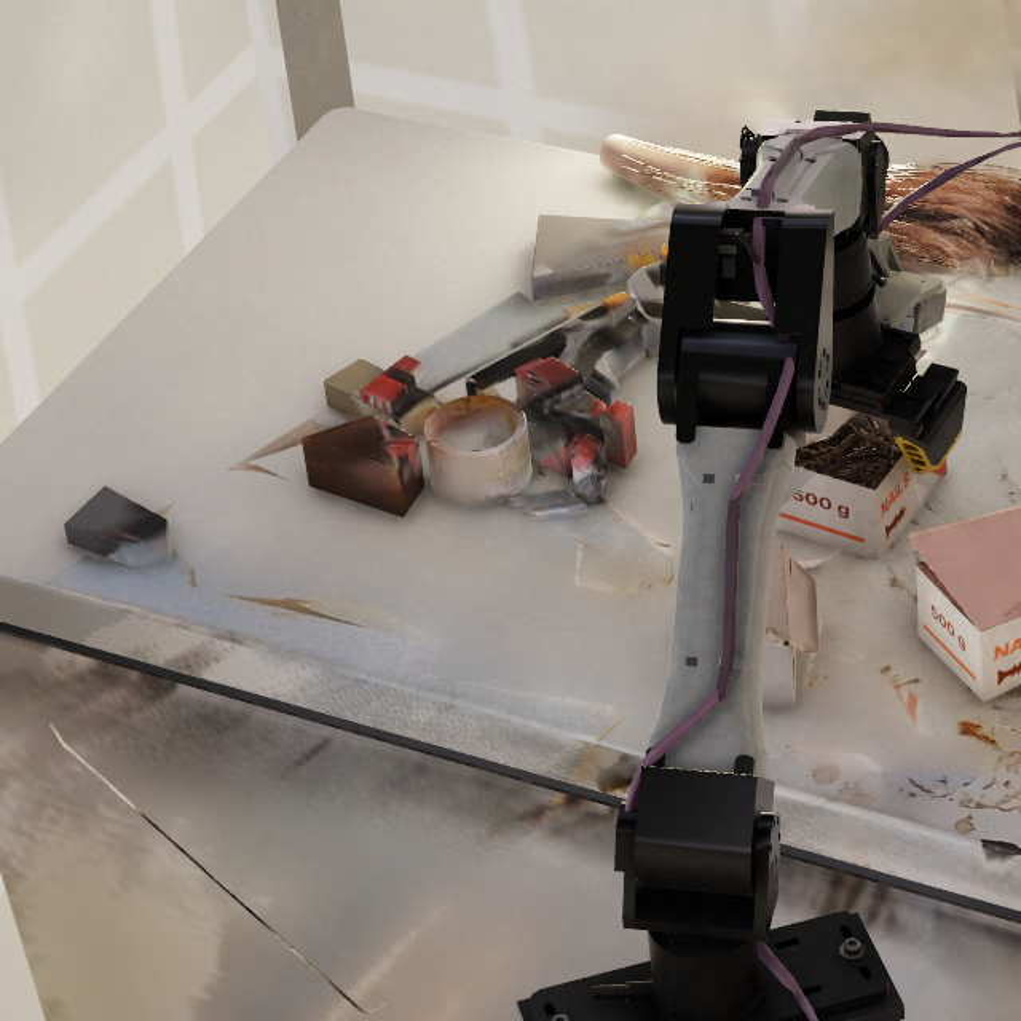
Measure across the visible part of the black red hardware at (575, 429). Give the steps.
Real span ≈ 8.7 cm
Edge pixels: (529, 400), (628, 464)
Apparent span = √((628 − 529)² + (464 − 400)²) = 118 px
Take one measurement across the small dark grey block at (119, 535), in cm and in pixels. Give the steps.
Real span ≈ 4.6 cm
Edge pixels: (108, 558), (136, 502)
Apparent span = √((136 − 108)² + (558 − 502)²) = 63 px
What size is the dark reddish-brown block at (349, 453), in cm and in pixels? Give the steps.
Real span ≈ 9.1 cm
Edge pixels: (301, 437), (424, 479)
Apparent span = √((424 − 301)² + (479 − 437)²) = 130 px
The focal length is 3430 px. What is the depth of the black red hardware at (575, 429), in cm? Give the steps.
Distance = focal length × real span ÷ apparent span = 3430 × 8.7 ÷ 118 = 252.9 cm
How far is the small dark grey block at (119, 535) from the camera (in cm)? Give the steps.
Distance = focal length × real span ÷ apparent span = 3430 × 4.6 ÷ 63 = 250.4 cm
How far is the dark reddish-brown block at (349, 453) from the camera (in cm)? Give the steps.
Distance = focal length × real span ÷ apparent span = 3430 × 9.1 ÷ 130 = 240.1 cm
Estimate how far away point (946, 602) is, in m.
2.18
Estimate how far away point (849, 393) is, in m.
2.24
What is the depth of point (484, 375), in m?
2.45
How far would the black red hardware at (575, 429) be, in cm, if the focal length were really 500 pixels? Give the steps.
Distance = focal length × real span ÷ apparent span = 500 × 8.7 ÷ 118 = 36.9 cm
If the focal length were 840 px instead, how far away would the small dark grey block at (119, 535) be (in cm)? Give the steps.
Distance = focal length × real span ÷ apparent span = 840 × 4.6 ÷ 63 = 61.3 cm
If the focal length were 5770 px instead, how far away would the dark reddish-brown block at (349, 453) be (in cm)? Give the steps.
Distance = focal length × real span ÷ apparent span = 5770 × 9.1 ÷ 130 = 403.9 cm
